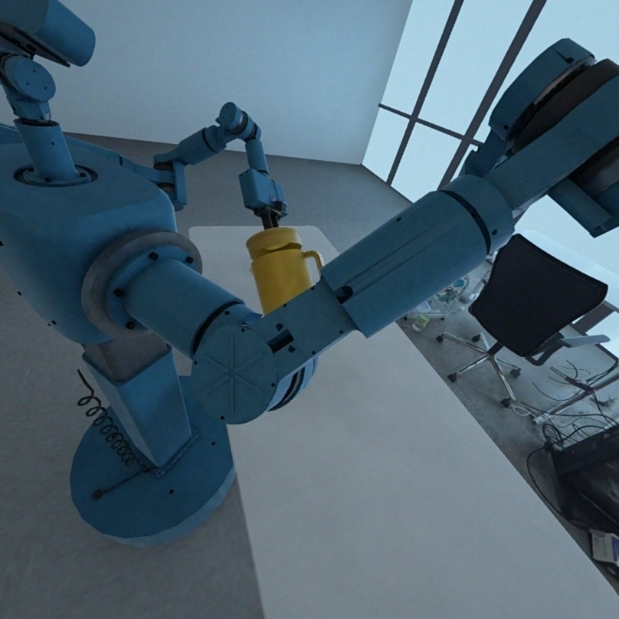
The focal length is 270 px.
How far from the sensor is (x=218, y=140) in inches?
27.35

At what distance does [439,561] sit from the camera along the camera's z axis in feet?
1.860

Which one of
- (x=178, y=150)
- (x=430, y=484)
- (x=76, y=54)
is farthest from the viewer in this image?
(x=178, y=150)

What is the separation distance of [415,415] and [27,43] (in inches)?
39.63

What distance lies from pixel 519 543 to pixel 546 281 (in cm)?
109.6

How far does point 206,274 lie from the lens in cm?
105.1

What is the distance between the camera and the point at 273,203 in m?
0.690

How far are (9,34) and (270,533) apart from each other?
32.68 inches

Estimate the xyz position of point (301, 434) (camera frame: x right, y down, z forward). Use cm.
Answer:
(-2.2, 31.6, 69.0)

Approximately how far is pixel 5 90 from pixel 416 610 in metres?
0.993

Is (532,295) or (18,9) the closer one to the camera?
(18,9)

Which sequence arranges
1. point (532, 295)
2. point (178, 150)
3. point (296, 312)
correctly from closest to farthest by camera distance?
1. point (296, 312)
2. point (178, 150)
3. point (532, 295)

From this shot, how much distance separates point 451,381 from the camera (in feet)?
6.172

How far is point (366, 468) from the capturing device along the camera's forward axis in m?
0.665

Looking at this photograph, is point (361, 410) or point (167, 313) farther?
point (361, 410)

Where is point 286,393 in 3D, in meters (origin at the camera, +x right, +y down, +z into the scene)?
(-0.026, 0.092, 0.299)

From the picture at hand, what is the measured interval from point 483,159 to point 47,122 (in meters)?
0.541

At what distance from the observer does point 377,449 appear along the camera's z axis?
70.3 cm

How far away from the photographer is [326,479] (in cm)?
63.0

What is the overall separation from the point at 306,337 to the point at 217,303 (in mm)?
147

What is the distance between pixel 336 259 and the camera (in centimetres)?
24.0

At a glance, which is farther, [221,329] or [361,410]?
[361,410]

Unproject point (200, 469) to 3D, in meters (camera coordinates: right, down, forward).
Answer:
(-0.399, 0.577, 0.993)
